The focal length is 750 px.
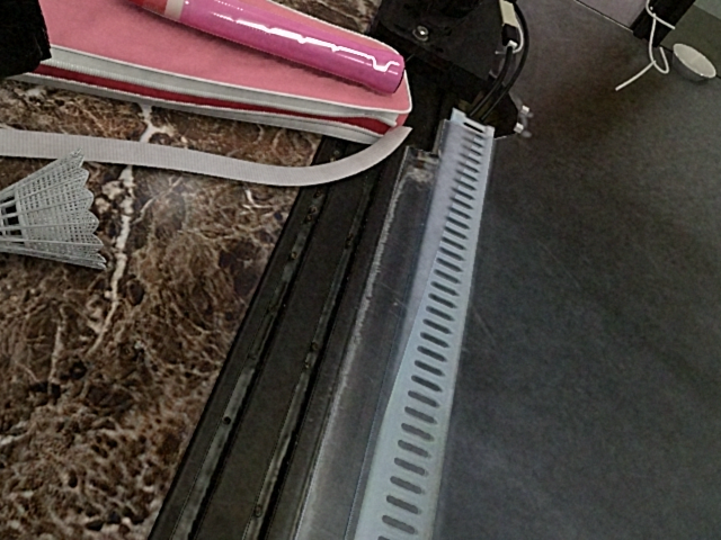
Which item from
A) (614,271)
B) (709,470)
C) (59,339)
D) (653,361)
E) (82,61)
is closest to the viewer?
(59,339)

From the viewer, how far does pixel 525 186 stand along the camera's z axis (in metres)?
0.59

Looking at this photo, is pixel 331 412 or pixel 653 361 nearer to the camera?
pixel 331 412

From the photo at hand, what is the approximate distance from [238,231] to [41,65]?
164 mm

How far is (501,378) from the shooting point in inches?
17.92

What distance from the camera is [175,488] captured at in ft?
1.11

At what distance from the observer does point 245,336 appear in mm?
404

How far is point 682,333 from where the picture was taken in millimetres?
554

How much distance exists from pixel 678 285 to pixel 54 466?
1.546 feet

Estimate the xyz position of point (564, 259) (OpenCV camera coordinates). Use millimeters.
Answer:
(150, -8, 553)

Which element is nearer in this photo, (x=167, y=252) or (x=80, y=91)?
(x=167, y=252)

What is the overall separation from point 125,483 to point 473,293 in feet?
0.83

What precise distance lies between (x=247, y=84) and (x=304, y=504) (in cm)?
26.9

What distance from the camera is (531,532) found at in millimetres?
396

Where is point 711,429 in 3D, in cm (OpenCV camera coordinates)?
(23.3, 10.6, 50.3)

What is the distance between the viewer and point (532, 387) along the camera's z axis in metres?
0.46

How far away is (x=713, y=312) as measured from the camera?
23.10 inches

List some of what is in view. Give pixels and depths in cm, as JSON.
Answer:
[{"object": "pink badminton racket", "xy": [358, 64], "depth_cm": 51.5}, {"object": "small white dish", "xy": [690, 56], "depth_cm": 86.7}]
